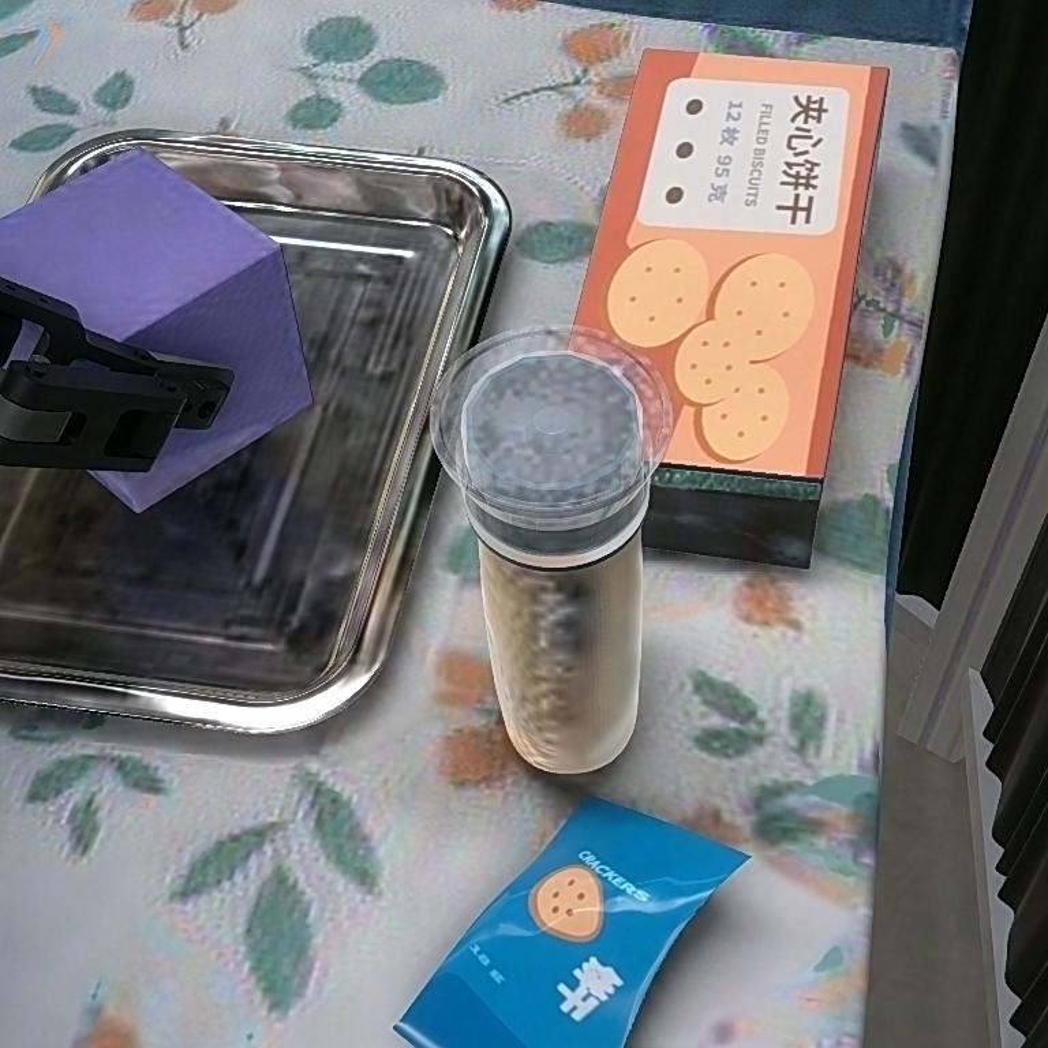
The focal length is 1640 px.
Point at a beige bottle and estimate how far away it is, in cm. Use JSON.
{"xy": [538, 637], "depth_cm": 43.2}
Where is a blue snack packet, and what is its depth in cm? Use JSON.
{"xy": [556, 934], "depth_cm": 45.3}
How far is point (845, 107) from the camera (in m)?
0.615
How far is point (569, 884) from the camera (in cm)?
46.1
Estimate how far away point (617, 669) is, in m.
0.450
